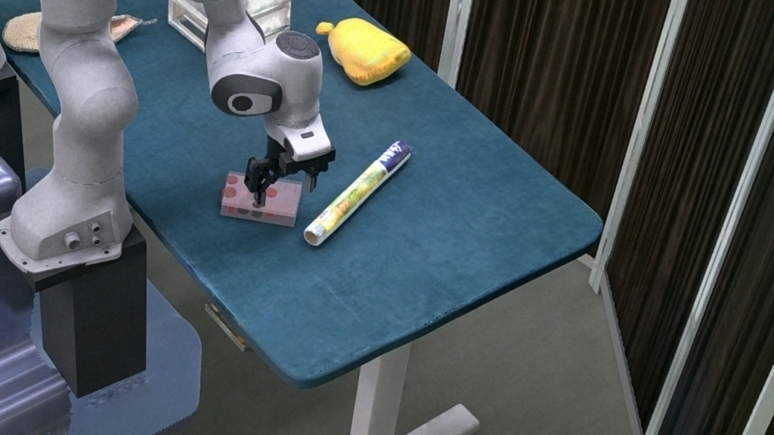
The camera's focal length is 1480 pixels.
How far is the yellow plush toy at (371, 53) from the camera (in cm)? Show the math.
True size ≈ 14.7 cm
Edge pixels: (344, 20), (389, 75)
Apparent size = √((389 − 344)² + (75 − 20)²) = 71 px
Distance from the camera = focal length × true size / apparent size = 1480 × 14.7 / 71 = 306.4 cm
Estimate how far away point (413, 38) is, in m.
3.749
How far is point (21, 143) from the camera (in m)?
2.912
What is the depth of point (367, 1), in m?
3.844
